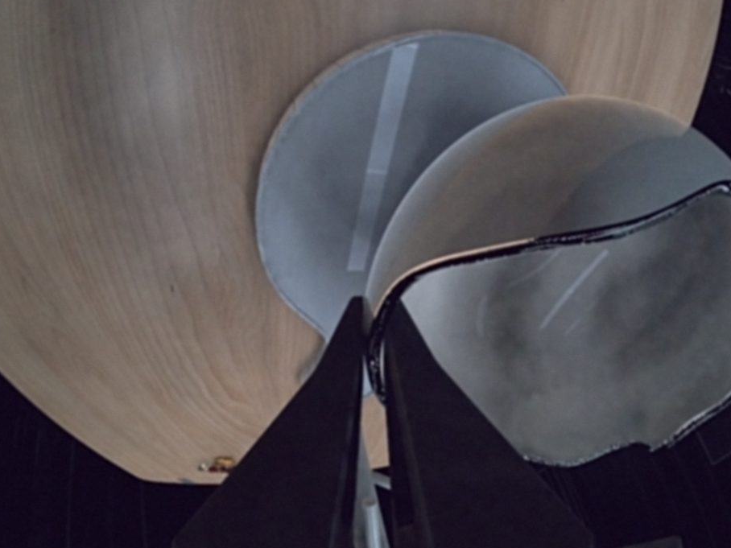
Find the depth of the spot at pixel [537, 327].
143 mm
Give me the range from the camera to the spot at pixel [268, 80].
96 mm
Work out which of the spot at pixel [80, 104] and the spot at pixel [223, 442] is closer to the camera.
The spot at pixel [80, 104]
